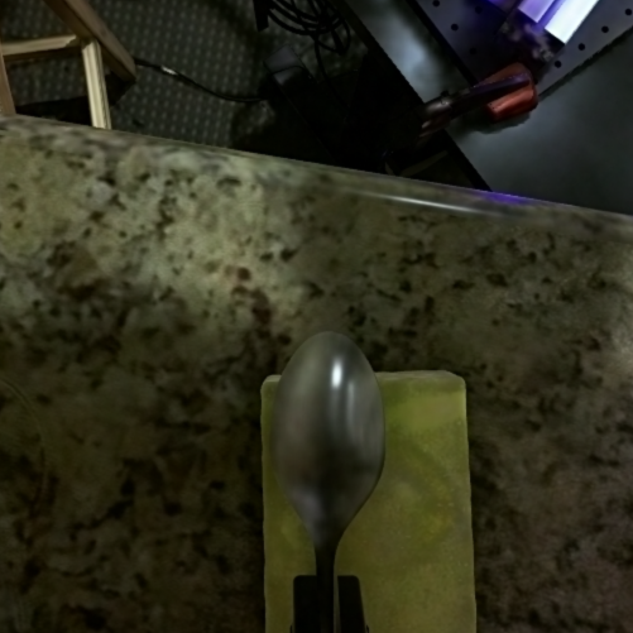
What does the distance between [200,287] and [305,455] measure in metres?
0.080

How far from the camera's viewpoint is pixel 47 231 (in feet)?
0.603

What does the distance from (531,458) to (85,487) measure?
165mm

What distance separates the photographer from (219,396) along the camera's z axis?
0.187 meters

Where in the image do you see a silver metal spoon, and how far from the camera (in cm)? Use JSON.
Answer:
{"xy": [343, 415], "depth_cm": 13.7}

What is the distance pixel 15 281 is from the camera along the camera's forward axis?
18.4 centimetres

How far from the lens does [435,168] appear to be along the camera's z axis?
115.7 centimetres

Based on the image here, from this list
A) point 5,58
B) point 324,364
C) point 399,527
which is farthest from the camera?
point 5,58

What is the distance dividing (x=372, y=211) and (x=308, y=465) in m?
0.097

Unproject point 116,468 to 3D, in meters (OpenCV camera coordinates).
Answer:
(-0.073, 0.055, 0.186)

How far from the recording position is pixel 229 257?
18.6 cm

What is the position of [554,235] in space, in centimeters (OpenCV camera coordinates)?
(9.0, -3.1, 18.9)

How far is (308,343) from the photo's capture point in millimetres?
148

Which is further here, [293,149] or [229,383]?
[293,149]

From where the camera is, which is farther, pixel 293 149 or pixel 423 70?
pixel 293 149

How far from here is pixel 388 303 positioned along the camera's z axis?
0.188 m

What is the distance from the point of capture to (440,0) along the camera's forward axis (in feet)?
1.313

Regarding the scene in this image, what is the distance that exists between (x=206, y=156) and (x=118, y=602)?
167mm
